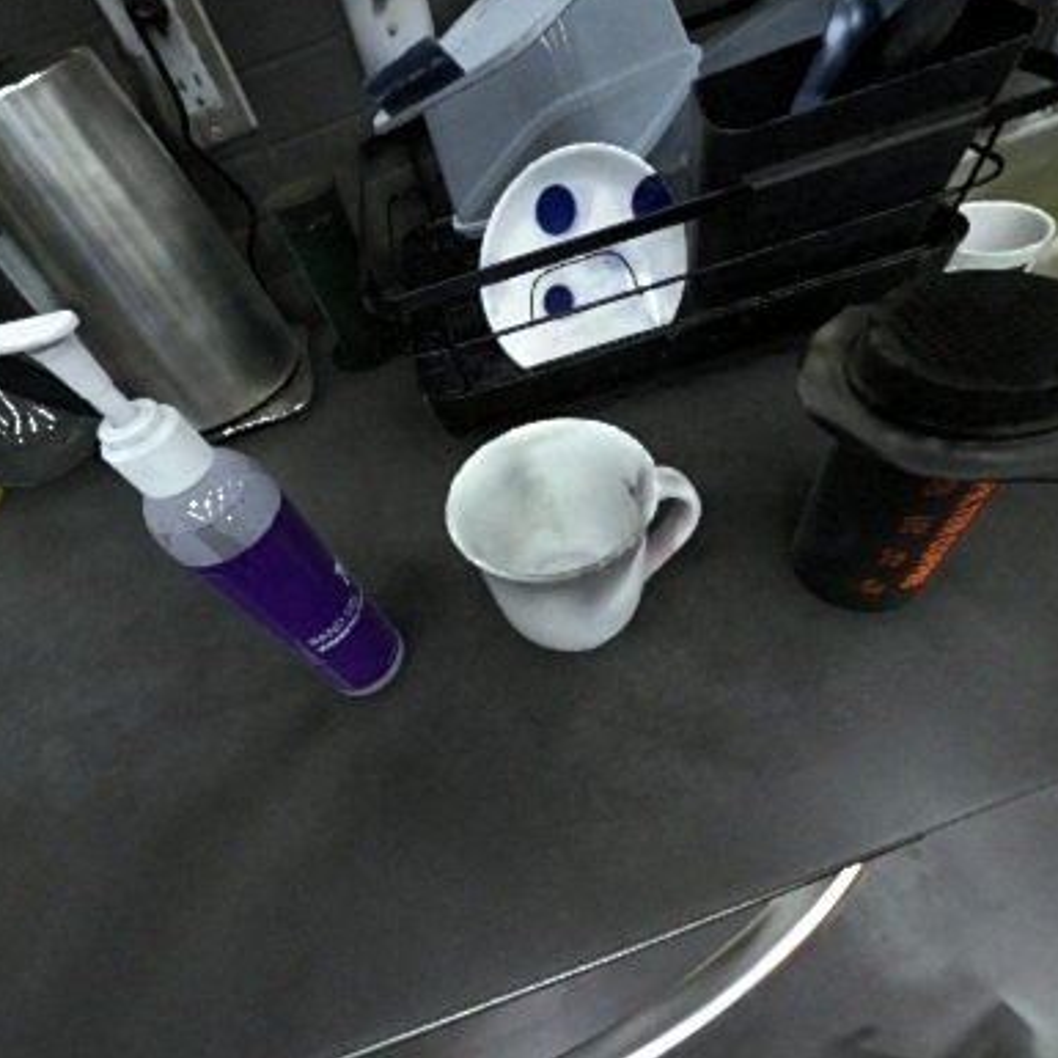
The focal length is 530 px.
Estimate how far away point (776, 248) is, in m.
0.316
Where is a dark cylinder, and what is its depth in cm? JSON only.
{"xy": [867, 515], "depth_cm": 21.8}
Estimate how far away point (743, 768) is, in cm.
23.9
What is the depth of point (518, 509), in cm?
28.1
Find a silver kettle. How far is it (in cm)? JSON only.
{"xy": [185, 333], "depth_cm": 40.0}
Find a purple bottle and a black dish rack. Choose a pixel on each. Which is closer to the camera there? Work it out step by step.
Purple bottle: pixel (276, 575), depth ~ 20.9 cm
Black dish rack: pixel (457, 339), depth ~ 46.8 cm
Compare the depths: 20.9 < 46.8
Closer: purple bottle
